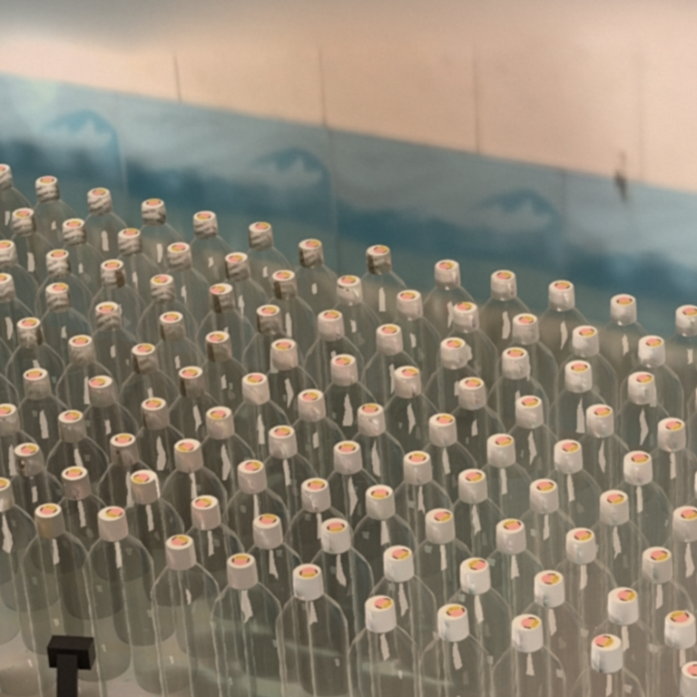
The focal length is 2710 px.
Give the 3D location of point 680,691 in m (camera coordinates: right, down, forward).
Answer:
(0.302, 0.312, 2.459)

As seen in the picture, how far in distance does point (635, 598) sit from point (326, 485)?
37.7 centimetres

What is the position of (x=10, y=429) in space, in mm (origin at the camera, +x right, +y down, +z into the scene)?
(-364, 88, 2926)

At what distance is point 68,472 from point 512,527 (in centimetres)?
47.7

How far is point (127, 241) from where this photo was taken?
3236mm

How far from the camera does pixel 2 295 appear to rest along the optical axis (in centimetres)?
316.6

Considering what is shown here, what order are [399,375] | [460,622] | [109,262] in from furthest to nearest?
[109,262] > [399,375] > [460,622]

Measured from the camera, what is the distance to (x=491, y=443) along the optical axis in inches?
110.35

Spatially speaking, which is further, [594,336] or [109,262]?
[109,262]

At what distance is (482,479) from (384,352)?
0.319 meters

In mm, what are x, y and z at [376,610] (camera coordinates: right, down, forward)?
(26, 248, 2568)

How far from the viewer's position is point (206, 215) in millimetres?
3270

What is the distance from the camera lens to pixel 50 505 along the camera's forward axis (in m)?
2.753

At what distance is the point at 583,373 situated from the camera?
2.909 metres

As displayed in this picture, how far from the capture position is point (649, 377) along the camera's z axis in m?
2.886

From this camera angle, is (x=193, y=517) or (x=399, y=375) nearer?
(x=193, y=517)

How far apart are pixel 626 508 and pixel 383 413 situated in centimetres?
31.7

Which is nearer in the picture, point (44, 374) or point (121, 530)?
point (121, 530)

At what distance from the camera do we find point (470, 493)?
2.742 meters

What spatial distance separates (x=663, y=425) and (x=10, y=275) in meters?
0.830

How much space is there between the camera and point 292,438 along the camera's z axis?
9.348 feet

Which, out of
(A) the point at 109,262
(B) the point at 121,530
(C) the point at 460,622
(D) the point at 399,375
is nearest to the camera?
(C) the point at 460,622

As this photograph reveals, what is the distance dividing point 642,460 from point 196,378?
1.705 feet
